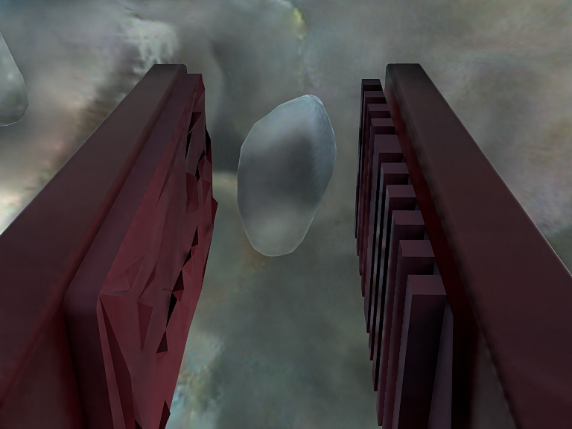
Of the two, pixel x=439, y=326 and pixel x=471, y=125, which is closest to the camera?
pixel x=439, y=326
Looking at this photo, is pixel x=308, y=303 farther from the camera than pixel x=191, y=94? Answer yes or no.
yes
Estimate how far pixel x=439, y=326 lies from pixel x=471, y=125 in the physical scene. Roughly is fine.
approximately 0.05 m
depth from camera for pixel x=103, y=48
Roughly is fine.
approximately 0.08 m
